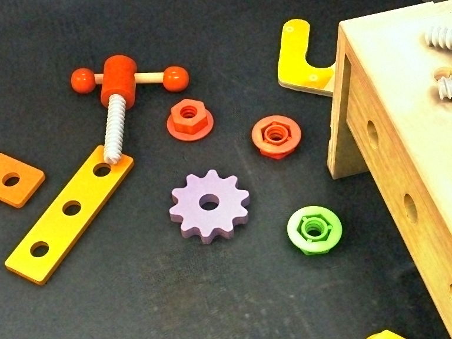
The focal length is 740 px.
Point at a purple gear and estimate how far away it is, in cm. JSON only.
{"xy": [230, 218], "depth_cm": 47.5}
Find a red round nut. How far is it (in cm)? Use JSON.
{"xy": [293, 138], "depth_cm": 50.9}
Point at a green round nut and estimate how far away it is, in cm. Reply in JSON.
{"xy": [298, 235], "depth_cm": 46.0}
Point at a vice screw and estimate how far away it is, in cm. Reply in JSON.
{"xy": [123, 72], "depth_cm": 54.3}
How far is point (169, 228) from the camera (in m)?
0.485
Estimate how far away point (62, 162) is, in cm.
52.4
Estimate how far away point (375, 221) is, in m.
0.479
